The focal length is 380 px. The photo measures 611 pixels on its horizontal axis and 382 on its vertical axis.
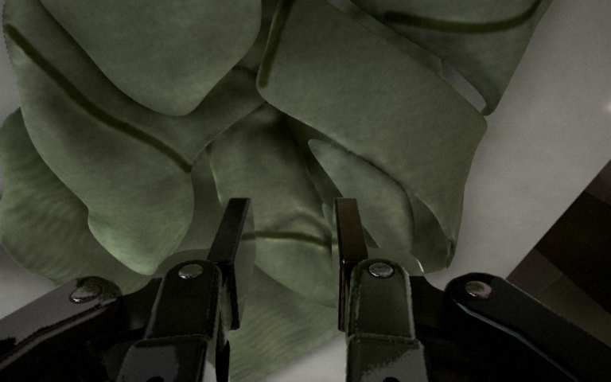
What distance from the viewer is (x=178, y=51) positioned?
119 mm

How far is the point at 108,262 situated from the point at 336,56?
160 mm

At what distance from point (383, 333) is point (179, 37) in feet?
0.333

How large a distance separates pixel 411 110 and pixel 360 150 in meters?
0.021

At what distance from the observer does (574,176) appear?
205 millimetres

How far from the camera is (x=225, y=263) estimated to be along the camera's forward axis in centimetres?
8.6

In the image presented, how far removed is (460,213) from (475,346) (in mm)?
110

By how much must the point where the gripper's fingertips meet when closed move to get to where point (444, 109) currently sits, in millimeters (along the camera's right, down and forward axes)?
(52, -40, 8)

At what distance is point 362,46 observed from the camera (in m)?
0.120

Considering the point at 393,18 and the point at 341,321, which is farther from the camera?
the point at 393,18

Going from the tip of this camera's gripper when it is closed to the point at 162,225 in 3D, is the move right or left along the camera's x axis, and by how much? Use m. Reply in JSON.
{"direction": "left", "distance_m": 0.056}

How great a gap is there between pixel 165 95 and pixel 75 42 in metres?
0.033

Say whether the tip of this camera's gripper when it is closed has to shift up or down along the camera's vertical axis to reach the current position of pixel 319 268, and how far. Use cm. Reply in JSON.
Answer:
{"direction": "down", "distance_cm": 2.7}

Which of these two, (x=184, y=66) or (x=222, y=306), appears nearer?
(x=222, y=306)

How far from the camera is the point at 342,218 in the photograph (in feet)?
0.344

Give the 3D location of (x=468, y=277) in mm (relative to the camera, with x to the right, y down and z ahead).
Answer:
(33, 17, 76)

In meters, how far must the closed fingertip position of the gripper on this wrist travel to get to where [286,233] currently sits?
0.055

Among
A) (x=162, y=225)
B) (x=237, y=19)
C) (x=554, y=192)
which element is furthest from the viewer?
(x=554, y=192)

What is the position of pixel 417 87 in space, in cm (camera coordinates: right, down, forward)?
(3.8, -3.5, 12.7)

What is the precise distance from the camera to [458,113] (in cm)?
13.6

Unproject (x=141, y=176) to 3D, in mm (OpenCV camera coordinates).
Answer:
(-63, -6, 145)

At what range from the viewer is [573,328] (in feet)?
0.209

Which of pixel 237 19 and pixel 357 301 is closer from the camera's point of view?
pixel 357 301

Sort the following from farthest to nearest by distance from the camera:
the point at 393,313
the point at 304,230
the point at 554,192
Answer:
the point at 554,192
the point at 304,230
the point at 393,313

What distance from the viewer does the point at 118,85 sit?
128mm

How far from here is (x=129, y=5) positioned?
0.109 meters

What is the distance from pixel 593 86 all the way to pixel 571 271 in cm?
36.2
